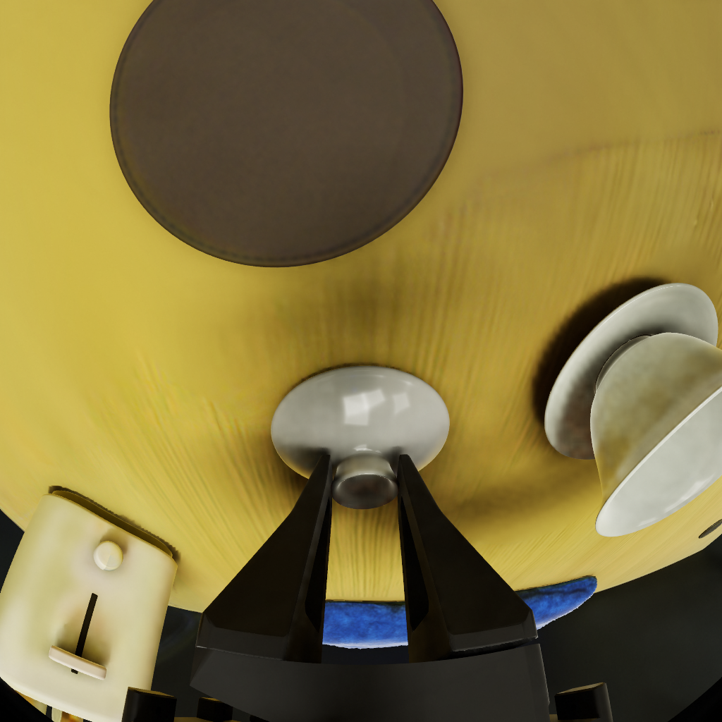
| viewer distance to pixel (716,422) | 9.4 cm. |
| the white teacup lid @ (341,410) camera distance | 12.4 cm. |
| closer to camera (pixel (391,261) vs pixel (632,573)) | Pixel (391,261). |
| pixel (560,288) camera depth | 10.9 cm. |
